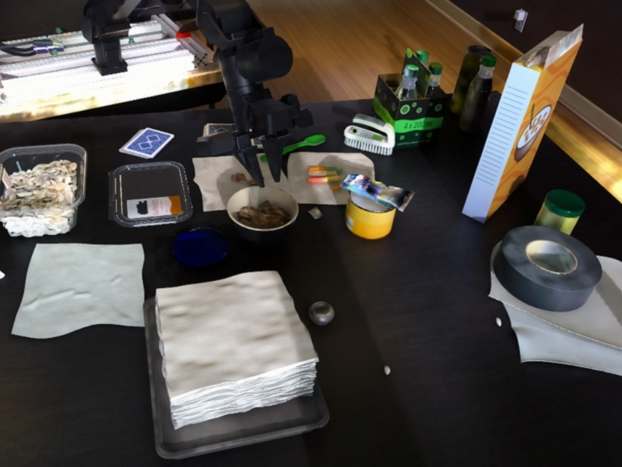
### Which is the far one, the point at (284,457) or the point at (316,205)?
the point at (316,205)

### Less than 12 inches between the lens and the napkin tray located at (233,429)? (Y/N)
N

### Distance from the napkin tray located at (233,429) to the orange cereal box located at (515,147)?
approx. 24.7 inches

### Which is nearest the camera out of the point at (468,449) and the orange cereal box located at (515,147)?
the point at (468,449)

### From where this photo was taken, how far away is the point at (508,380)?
approx. 30.5 inches

